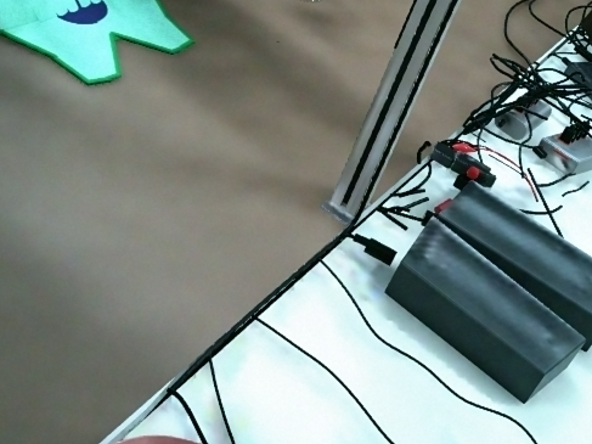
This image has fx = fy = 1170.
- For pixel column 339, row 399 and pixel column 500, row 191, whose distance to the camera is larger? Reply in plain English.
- Between pixel column 500, row 191 and pixel column 339, row 399, the one that lies farther from the camera is pixel column 500, row 191.
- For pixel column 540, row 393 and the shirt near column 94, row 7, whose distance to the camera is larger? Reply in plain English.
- Between the shirt near column 94, row 7 and pixel column 540, row 393, the one that lies farther from the camera is the shirt near column 94, row 7.
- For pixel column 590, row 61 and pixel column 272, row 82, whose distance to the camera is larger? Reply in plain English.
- Between pixel column 272, row 82 and pixel column 590, row 61, the one that lies farther from the camera is pixel column 590, row 61.
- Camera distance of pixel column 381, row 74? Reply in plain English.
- In camera coordinates, pixel column 381, row 74 has a depth of 183 cm.
